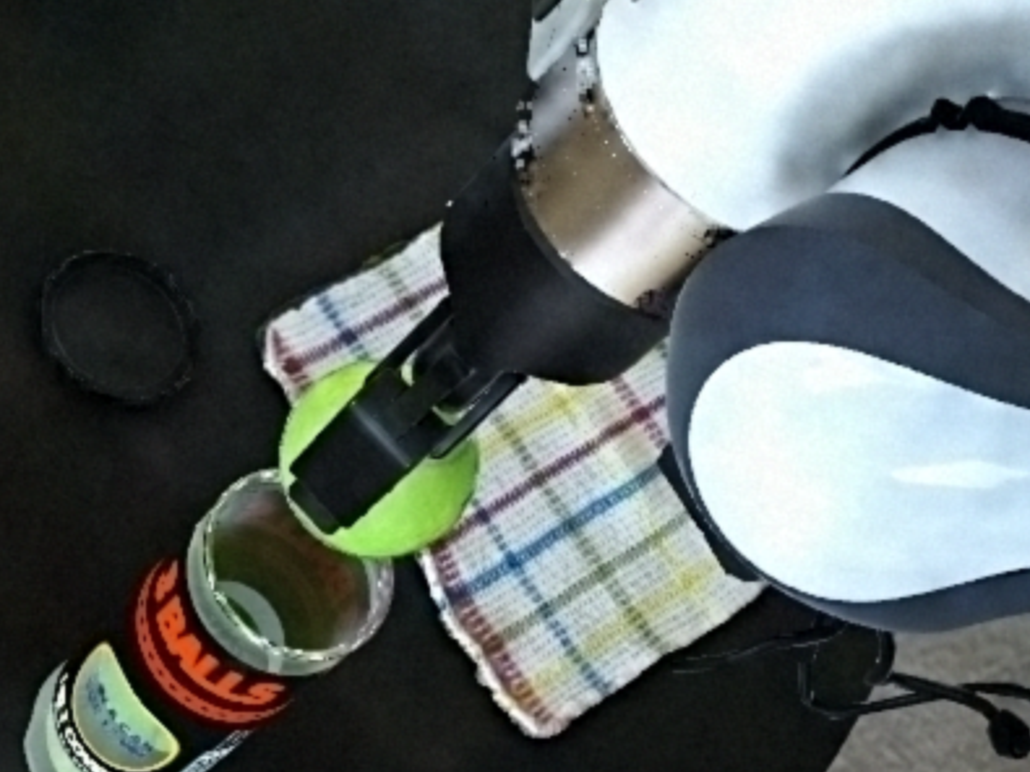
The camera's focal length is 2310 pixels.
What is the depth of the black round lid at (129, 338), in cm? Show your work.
Real span ≈ 8.2 cm
Edges: (57, 266), (179, 388)
Span in the image = sqrt((179 - 57)^2 + (388 - 266)^2) = 173 px
Distance = focal length * real span / span in the image = 2310 * 8.2 / 173 = 109.5 cm
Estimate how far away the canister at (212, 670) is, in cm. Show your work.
Real span ≈ 7.2 cm
Edges: (130, 593), (265, 720)
Span in the image = sqrt((265 - 130)^2 + (720 - 593)^2) = 185 px
Distance = focal length * real span / span in the image = 2310 * 7.2 / 185 = 89.9 cm
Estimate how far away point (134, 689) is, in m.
0.88
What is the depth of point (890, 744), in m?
2.24
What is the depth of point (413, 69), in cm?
127.7
